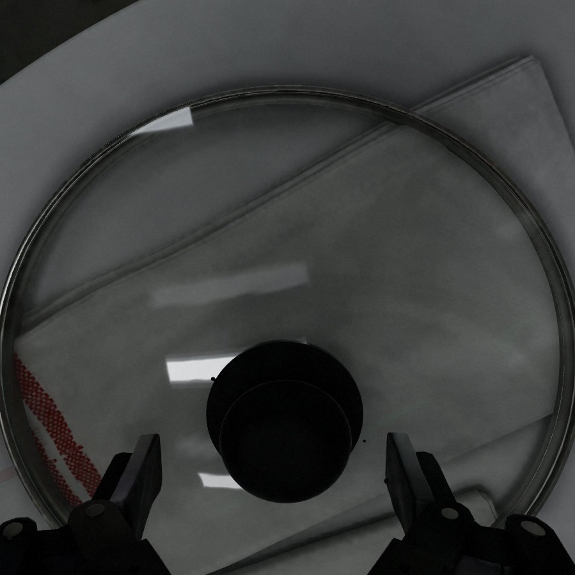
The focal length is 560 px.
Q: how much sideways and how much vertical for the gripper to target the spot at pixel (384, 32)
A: right 4.3 centimeters, up 14.4 centimeters
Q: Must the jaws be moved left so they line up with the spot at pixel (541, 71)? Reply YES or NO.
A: NO
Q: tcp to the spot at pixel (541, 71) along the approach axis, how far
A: ~4.1 centimeters
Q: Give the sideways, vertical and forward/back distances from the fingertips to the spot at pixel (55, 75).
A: left 8.7 centimeters, up 12.8 centimeters, forward 5.2 centimeters
